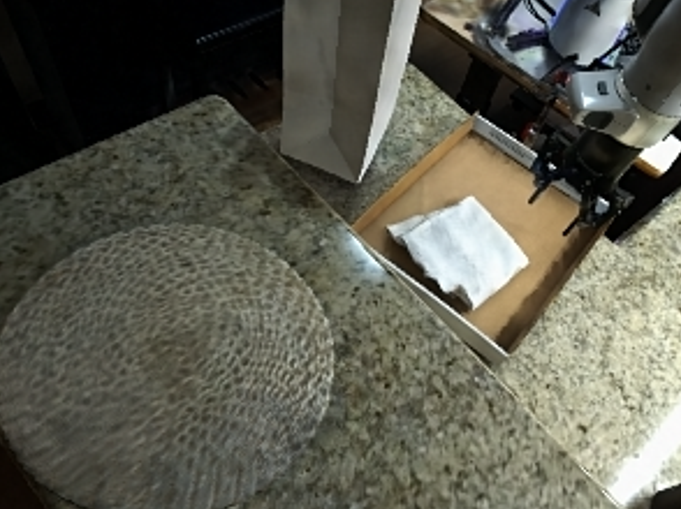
Q1. Estimate the true distance between pixel 429,445 and the white napkin at 452,246. [m] Digits only.
A1. 0.387

Q2. What's the depth of pixel 631,216 in this frame in m? Digits only.
A2. 2.298

Q3. Looking at this photo, is pixel 496,401 farther from the camera than the white napkin at 452,246?
A3. no

Q4. distance from pixel 337,285 to pixel 631,216 in m? Digits only.
A4. 2.017

Q5. Estimate the distance between the camera and pixel 156,292. [m] Digits only.
A5. 0.670

Q6. Estimate the distance between the camera and pixel 554,241. [m] Digits only.
A6. 0.972

Q7. Need the farther of pixel 107,190 and pixel 429,445 from the camera.
A7. pixel 107,190

